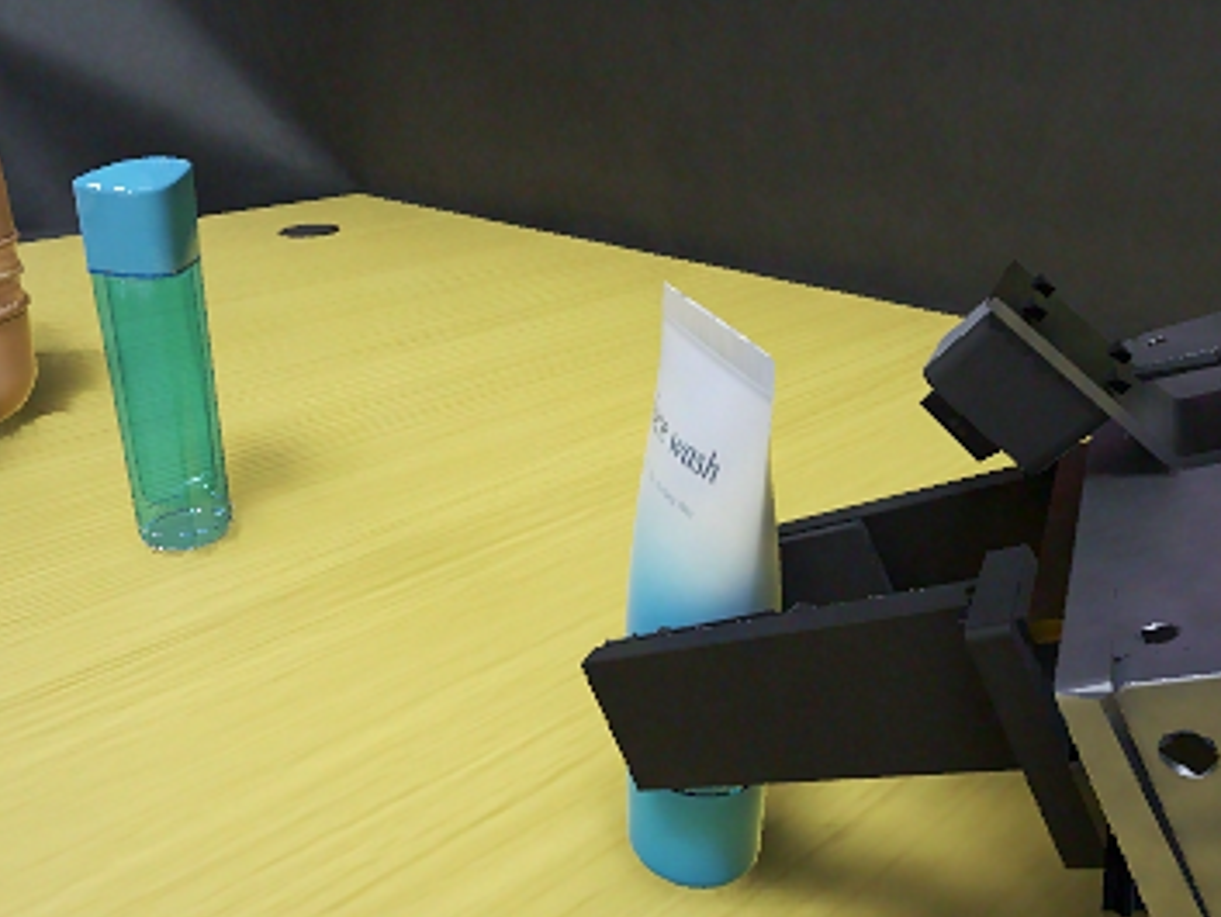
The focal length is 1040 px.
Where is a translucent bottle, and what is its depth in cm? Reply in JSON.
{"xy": [160, 416], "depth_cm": 36.2}
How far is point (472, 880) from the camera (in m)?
0.23
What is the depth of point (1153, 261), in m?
0.53
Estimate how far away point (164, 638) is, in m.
0.33
